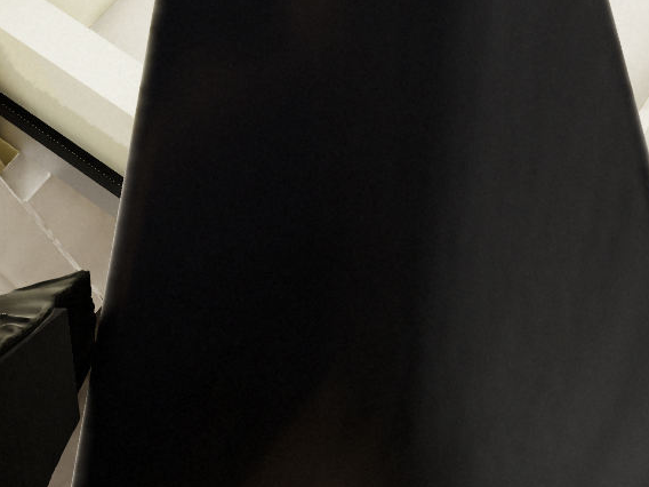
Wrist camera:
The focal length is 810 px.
Is pixel (x=278, y=303) more than 20 cm from where the picture was taken? Yes or no? no
Is pixel (x=272, y=61) more than 7 cm from where the picture was taken? Yes or no? yes
Is pixel (x=115, y=265) more than 20 cm from where the picture was taken? Yes or no? no
